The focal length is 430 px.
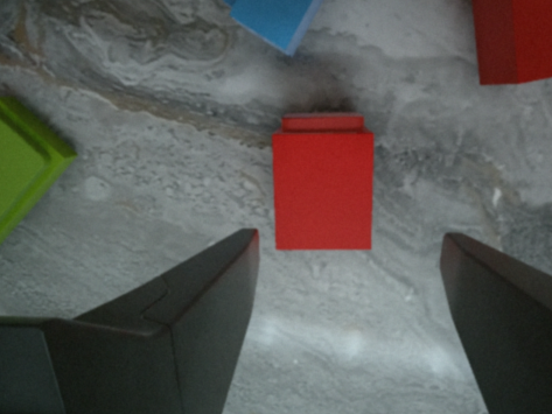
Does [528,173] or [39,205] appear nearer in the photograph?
[528,173]

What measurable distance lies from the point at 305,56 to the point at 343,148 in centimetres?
4.5

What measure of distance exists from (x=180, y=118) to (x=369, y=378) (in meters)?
0.136

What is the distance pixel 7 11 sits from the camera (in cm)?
16.3

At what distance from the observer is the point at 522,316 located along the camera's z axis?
0.069 metres

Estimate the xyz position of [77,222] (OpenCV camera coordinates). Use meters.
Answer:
(-0.081, 0.006, 0.183)

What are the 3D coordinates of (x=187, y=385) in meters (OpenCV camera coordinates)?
(-0.014, 0.028, 0.068)

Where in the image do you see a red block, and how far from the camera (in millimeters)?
(308,177), 136 millimeters

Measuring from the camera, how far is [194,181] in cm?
17.3

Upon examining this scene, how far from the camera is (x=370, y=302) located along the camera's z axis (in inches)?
7.06

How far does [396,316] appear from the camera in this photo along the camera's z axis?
0.590 feet

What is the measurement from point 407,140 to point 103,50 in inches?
4.68

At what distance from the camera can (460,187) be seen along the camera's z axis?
0.163 m

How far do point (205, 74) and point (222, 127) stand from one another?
21 millimetres

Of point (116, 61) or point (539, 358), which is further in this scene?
point (116, 61)

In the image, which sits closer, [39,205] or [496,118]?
[496,118]

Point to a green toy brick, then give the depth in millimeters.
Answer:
[9,156], 162 millimeters

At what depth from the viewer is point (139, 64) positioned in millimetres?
163

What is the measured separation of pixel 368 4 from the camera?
0.149 metres
